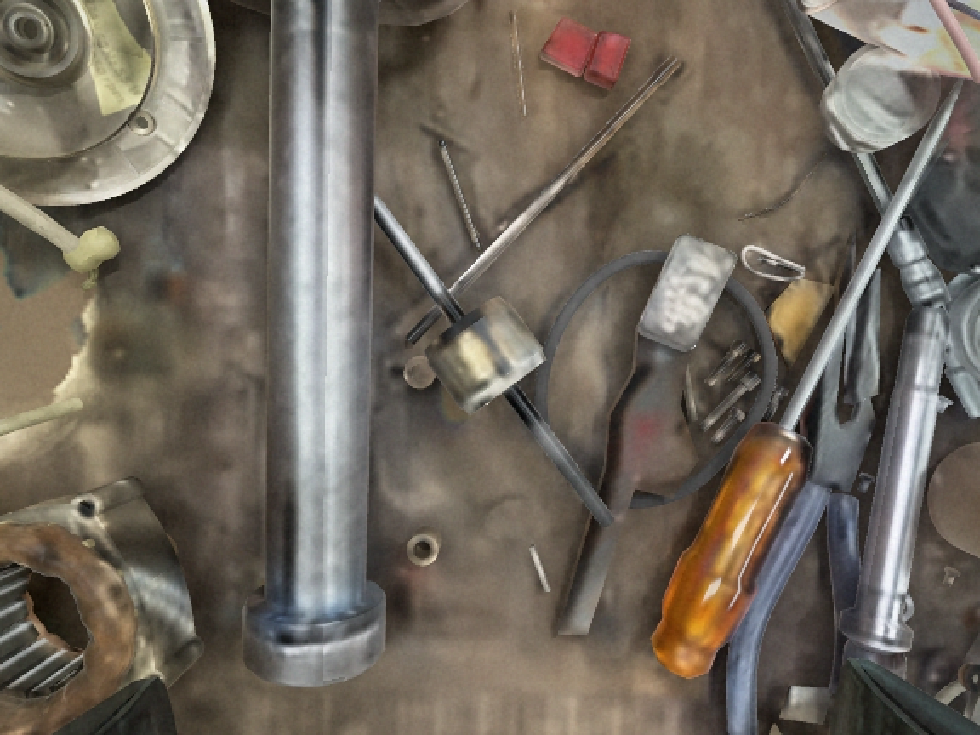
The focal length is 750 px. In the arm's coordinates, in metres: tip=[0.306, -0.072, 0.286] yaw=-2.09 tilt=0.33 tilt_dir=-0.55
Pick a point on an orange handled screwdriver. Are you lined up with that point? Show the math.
Orange handled screwdriver: at (769, 489)
Going straight down, the gripper lands at: (495, 459)
Error right in the picture ~ 0.101 m
Error up in the picture ~ -0.009 m
Picture right, in the arm's axes = (cos(yaw), sin(yaw)) = (cos(-2.09), sin(-2.09)) = (-0.496, -0.868)
Picture up, in the arm's axes = (-sin(yaw), cos(yaw)) = (0.868, -0.496)
Move = error right * picture right + error up * picture up = 0.101 * (-0.496, -0.868) + (-0.009) * (0.868, -0.496) = (-0.058, -0.083) m
Target = tip + move = (0.306, -0.072) + (-0.058, -0.083) = (0.248, -0.155) m
Distance to move = sqrt((-0.058)**2 + (-0.083)**2) = 0.101 m
Lined up (within 0.02 m)? 0.101 >= 0.02, so no
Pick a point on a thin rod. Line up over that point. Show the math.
Thin rod: at (655, 79)
Going straight down, the gripper lands at: (495, 459)
Error right in the picture ~ 0.067 m
Error up in the picture ~ 0.147 m
Picture right, in the arm's axes = (cos(yaw), sin(yaw)) = (cos(-2.09), sin(-2.09)) = (-0.496, -0.868)
Picture up, in the arm's axes = (-sin(yaw), cos(yaw)) = (0.868, -0.496)
Move = error right * picture right + error up * picture up = 0.067 * (-0.496, -0.868) + 0.147 * (0.868, -0.496) = (0.094, -0.131) m
Target = tip + move = (0.306, -0.072) + (0.094, -0.131) = (0.400, -0.203) m
Distance to move = sqrt(0.094**2 + (-0.131)**2) = 0.161 m
Lined up already (within 0.02 m)? 0.161 >= 0.02, so no
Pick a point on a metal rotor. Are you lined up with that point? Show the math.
Metal rotor: at (473, 339)
Going straight down, the gripper lands at: (495, 459)
Error right in the picture ~ -0.006 m
Error up in the picture ~ 0.047 m
Picture right, in the arm's axes = (cos(yaw), sin(yaw)) = (cos(-2.09), sin(-2.09)) = (-0.496, -0.868)
Picture up, in the arm's axes = (-sin(yaw), cos(yaw)) = (0.868, -0.496)
Move = error right * picture right + error up * picture up = -0.006 * (-0.496, -0.868) + 0.047 * (0.868, -0.496) = (0.044, -0.018) m
Target = tip + move = (0.306, -0.072) + (0.044, -0.018) = (0.350, -0.090) m
Distance to move = sqrt(0.044**2 + (-0.018)**2) = 0.048 m
Lined up (within 0.02 m)? 0.048 >= 0.02, so no
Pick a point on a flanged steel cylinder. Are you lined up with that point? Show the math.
Flanged steel cylinder: at (308, 256)
Going straight down, the gripper lands at: (495, 459)
Error right in the picture ~ -0.058 m
Error up in the picture ~ 0.076 m
Picture right, in the arm's axes = (cos(yaw), sin(yaw)) = (cos(-2.09), sin(-2.09)) = (-0.496, -0.868)
Picture up, in the arm's axes = (-sin(yaw), cos(yaw)) = (0.868, -0.496)
Move = error right * picture right + error up * picture up = -0.058 * (-0.496, -0.868) + 0.076 * (0.868, -0.496) = (0.095, 0.013) m
Target = tip + move = (0.306, -0.072) + (0.095, 0.013) = (0.401, -0.059) m
Distance to move = sqrt(0.095**2 + 0.013**2) = 0.096 m
Lined up (within 0.02 m)? 0.096 >= 0.02, so no
